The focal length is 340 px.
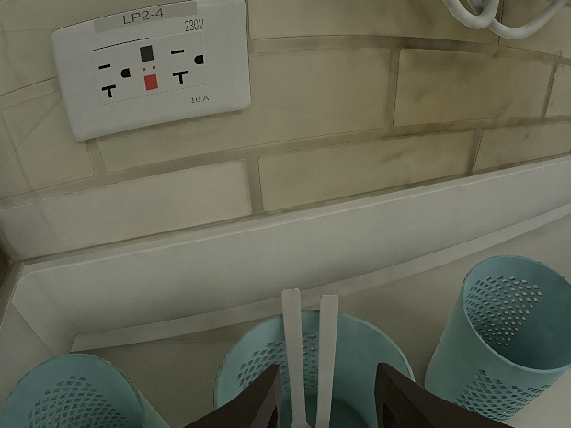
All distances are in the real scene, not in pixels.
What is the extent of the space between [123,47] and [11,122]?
9.6 cm

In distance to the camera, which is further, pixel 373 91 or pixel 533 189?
pixel 533 189

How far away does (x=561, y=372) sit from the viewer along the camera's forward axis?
0.402 feet

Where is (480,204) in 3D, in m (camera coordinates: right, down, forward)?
(0.205, -0.009, 0.316)

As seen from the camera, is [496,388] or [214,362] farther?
[214,362]

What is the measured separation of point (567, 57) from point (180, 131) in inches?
15.67

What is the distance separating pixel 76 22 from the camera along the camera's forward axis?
5.89 inches

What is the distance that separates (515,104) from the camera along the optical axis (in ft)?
0.884

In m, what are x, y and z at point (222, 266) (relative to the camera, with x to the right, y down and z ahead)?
(-0.051, 0.042, 0.265)

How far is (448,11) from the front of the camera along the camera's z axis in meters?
0.202

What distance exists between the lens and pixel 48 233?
219mm

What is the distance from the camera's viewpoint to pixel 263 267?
0.912 ft

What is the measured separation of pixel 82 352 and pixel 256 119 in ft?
0.863

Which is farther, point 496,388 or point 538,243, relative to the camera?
point 538,243

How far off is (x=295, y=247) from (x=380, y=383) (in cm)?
18.3

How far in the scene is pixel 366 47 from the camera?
0.207 metres

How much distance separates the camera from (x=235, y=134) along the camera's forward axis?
221 mm
